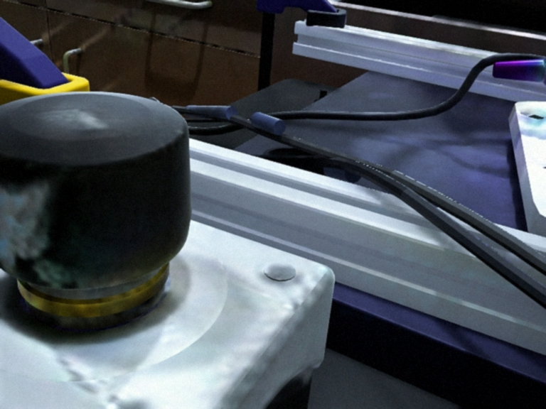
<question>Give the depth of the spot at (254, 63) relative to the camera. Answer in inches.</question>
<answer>~31.2 inches</answer>
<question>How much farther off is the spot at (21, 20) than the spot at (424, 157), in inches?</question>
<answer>~28.0 inches</answer>
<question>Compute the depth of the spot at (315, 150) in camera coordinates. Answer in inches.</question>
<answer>~8.6 inches</answer>
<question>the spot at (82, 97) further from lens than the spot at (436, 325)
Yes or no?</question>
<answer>no</answer>
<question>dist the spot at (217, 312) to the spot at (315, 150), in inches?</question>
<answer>~4.6 inches</answer>
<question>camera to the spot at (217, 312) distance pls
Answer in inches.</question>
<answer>~4.5 inches</answer>
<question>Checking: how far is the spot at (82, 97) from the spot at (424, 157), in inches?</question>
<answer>~8.6 inches</answer>
